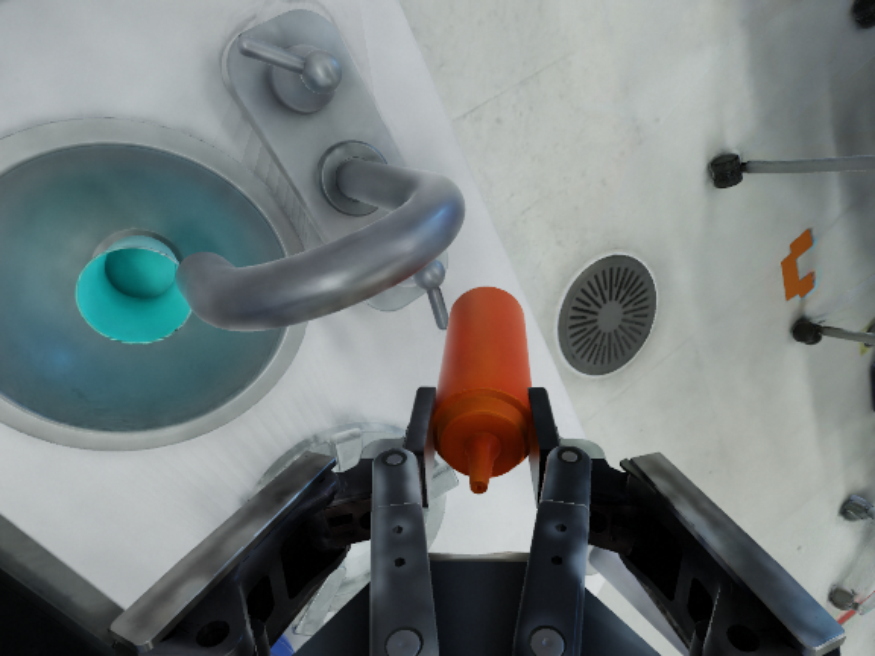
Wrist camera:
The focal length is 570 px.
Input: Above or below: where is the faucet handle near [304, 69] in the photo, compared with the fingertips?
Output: Above
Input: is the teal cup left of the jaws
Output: Yep
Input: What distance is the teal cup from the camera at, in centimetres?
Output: 30.2
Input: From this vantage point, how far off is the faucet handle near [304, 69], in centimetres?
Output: 22.8
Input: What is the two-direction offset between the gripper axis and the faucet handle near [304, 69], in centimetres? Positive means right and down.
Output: [-7.1, -10.8]
